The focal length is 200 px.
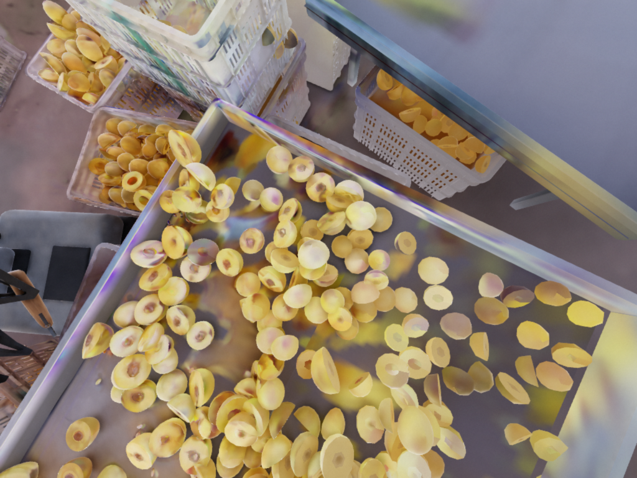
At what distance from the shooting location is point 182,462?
42.6 centimetres

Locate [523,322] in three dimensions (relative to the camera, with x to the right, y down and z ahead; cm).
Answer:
(45.9, 18.7, 43.9)

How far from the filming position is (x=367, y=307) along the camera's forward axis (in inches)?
17.13

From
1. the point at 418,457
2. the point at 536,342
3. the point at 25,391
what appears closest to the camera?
the point at 418,457

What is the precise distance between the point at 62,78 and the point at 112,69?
172 millimetres

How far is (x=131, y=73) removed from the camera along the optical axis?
2.459 feet

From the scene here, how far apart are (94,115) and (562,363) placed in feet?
4.999

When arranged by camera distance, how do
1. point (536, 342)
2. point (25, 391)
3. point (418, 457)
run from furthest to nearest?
point (25, 391) → point (536, 342) → point (418, 457)

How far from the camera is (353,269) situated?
451 mm

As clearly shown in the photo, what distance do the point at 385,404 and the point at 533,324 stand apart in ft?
1.199

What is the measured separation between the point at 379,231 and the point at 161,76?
2.866 feet

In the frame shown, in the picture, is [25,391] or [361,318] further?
[25,391]

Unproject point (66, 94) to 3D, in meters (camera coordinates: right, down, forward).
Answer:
(-0.929, -0.530, 0.723)

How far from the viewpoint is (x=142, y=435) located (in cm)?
44.3

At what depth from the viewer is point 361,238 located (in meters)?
0.458

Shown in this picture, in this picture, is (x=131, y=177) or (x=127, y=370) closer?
(x=127, y=370)

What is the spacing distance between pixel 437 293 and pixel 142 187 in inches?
36.59

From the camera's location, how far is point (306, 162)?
479mm

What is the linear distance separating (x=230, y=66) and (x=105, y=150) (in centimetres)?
60.9

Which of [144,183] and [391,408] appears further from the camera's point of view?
[144,183]

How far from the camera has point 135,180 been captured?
66.8 centimetres

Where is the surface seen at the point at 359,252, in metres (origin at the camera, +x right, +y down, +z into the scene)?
(0.094, 0.031, 0.451)

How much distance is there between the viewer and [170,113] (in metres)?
0.953
